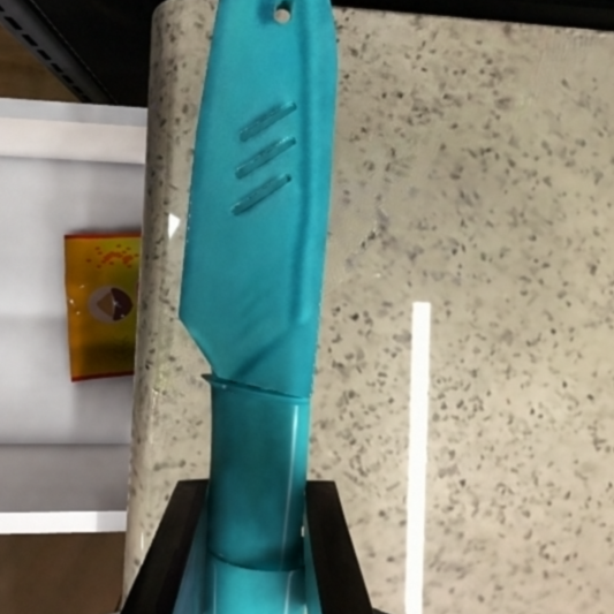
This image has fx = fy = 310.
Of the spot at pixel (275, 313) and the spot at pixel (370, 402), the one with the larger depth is the spot at pixel (370, 402).
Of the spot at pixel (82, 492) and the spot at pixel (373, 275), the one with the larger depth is the spot at pixel (82, 492).
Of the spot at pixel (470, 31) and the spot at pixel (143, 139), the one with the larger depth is the spot at pixel (143, 139).
